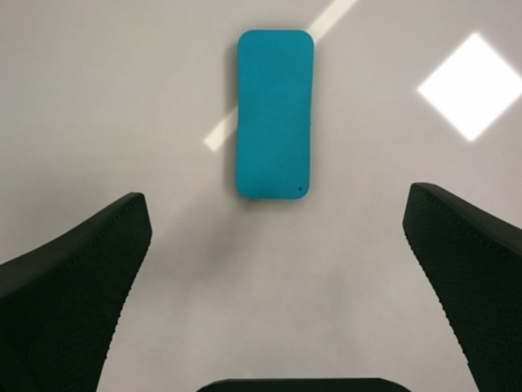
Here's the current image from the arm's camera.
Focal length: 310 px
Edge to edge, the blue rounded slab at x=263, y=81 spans 0.047 m.
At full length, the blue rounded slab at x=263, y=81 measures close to 0.108 m.
